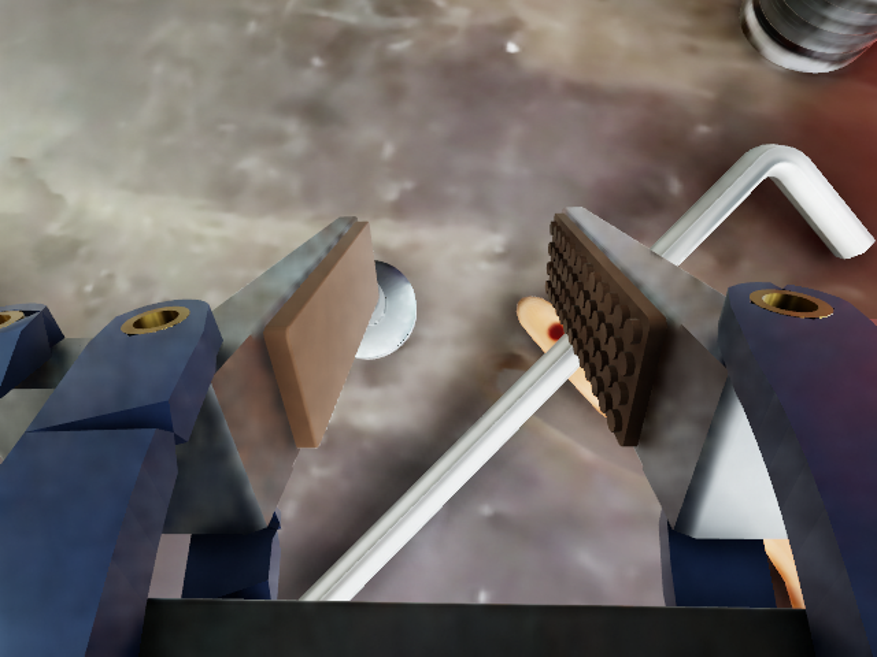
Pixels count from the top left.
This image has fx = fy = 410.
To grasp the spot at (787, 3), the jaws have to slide right.
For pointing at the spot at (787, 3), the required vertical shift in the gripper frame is up.
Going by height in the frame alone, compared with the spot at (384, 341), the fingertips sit higher.
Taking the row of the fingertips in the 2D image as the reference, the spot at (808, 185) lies above it.
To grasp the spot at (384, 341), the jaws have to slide left.
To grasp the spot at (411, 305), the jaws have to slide left.
